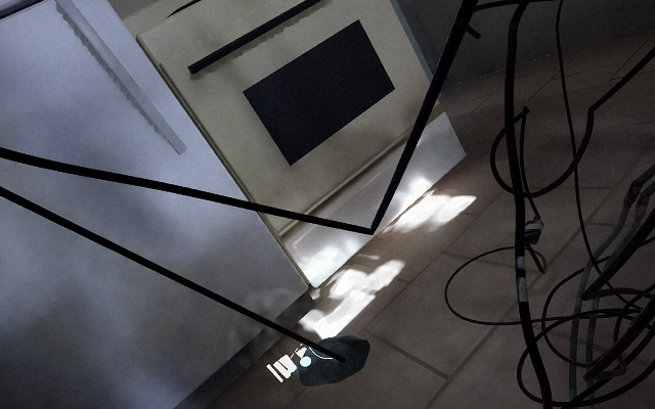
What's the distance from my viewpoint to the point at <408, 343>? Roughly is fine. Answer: 38 inches
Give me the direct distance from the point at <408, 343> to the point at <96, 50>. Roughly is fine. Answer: 38 inches
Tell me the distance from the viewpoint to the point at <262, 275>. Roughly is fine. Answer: 47 inches
